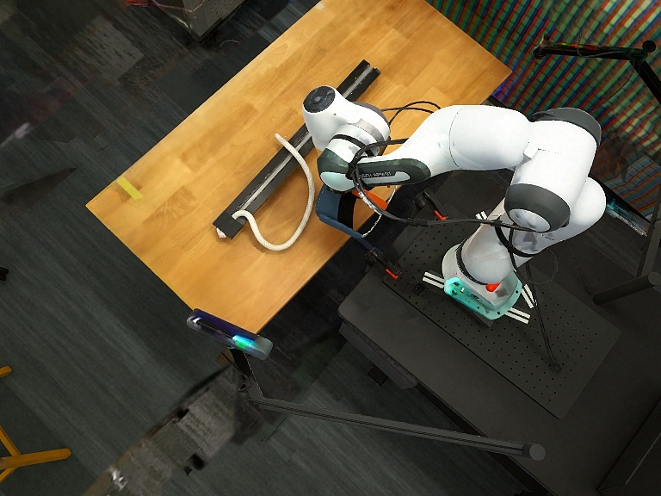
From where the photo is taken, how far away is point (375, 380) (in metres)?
2.24

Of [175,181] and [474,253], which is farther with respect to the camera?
[175,181]

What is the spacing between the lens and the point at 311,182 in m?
1.68

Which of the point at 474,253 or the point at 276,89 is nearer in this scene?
the point at 474,253

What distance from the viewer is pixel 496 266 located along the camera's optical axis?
4.052ft

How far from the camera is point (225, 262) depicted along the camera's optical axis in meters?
1.66

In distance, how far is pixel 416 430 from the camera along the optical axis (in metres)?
1.23

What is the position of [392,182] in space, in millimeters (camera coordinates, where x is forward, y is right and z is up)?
(1109, 114, 122)

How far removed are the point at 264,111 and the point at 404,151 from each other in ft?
2.73

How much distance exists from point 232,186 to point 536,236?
0.91 meters

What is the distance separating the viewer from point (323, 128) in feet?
3.97

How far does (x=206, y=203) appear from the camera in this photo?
169.8cm

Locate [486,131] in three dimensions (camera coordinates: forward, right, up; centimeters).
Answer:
(95.2, 24.9, 18.6)

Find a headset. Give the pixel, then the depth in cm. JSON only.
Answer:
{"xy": [338, 205], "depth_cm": 150.0}

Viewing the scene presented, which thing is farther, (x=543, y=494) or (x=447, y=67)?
(x=543, y=494)

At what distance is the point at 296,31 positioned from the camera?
6.117 ft

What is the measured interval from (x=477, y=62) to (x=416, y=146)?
0.97m

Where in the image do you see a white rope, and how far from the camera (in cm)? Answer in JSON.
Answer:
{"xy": [311, 195], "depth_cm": 169.1}

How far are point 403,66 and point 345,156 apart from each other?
822 mm
